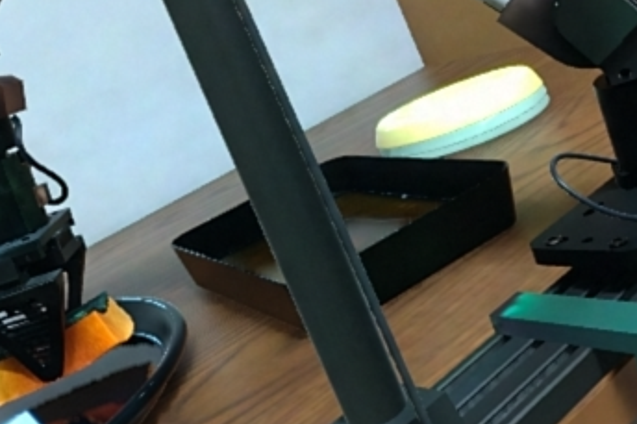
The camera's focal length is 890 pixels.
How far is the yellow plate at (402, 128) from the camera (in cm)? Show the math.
Physical span: about 17.5 cm
Edge pixels: (376, 138), (537, 74)
Span in pixels = sqrt((537 - 376)^2 + (138 - 74)^2) = 173 px
Depth = focal length * physical span / span in pixels = 890 * 17.5 / 173 = 90.0 cm
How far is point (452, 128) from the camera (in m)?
0.853
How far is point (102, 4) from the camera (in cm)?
109.6
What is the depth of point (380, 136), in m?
0.919
